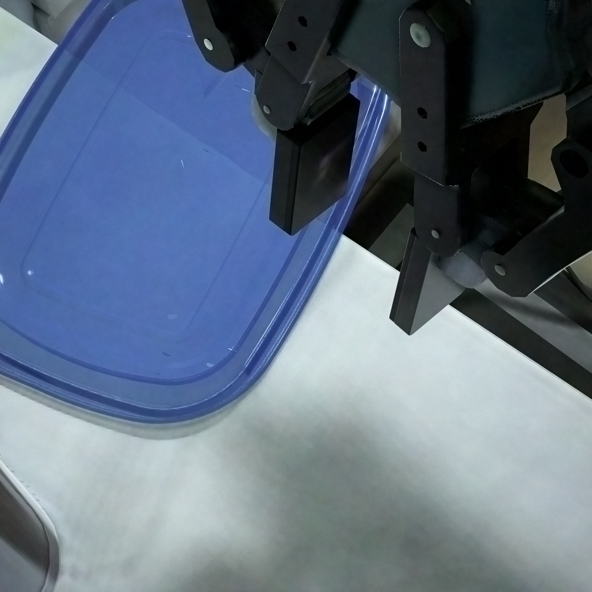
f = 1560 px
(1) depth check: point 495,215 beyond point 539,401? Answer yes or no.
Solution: No
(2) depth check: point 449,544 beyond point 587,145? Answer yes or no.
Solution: Yes
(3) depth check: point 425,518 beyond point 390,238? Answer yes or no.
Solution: No
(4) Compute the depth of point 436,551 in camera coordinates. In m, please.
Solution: Approx. 0.453 m
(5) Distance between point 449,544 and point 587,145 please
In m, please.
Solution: Approx. 0.197 m
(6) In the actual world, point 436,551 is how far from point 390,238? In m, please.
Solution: Approx. 1.079 m
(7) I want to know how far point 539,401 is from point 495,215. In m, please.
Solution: Approx. 0.151 m
